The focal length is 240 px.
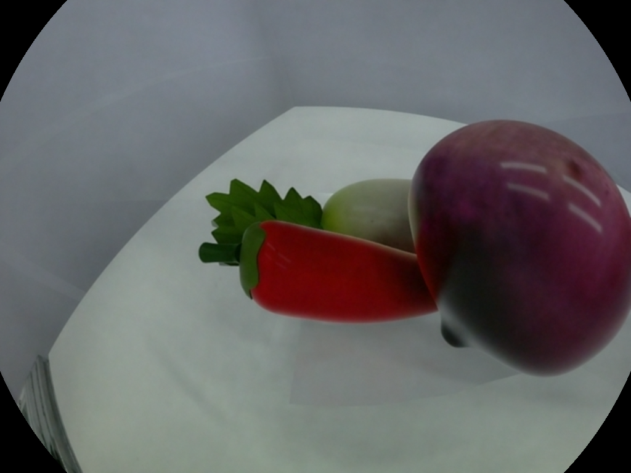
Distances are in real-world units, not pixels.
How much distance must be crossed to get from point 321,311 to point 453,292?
3.7cm

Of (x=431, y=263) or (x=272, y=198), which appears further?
(x=272, y=198)

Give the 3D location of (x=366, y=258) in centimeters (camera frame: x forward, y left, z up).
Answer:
(7.1, -1.6, -0.7)

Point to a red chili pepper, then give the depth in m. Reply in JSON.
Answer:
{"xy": [381, 286], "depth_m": 0.070}

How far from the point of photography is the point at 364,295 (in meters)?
0.068

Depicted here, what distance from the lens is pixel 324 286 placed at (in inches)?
2.48

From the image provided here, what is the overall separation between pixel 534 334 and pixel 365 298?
0.158 ft

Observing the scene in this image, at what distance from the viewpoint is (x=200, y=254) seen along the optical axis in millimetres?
65

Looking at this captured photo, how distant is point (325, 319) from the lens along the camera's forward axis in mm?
71

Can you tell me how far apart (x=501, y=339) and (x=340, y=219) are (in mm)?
85

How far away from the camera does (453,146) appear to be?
0.041 m

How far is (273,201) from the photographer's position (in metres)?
0.111

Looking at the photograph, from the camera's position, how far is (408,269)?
7.7 cm

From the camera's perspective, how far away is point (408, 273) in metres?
0.077

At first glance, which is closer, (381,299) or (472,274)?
(472,274)

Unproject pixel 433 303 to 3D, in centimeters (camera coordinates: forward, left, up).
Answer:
(8.1, -4.5, -2.6)

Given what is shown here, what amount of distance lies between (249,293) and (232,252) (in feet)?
0.043

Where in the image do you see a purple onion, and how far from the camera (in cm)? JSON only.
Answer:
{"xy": [565, 250], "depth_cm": 2.2}

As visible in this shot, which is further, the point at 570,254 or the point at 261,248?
the point at 261,248
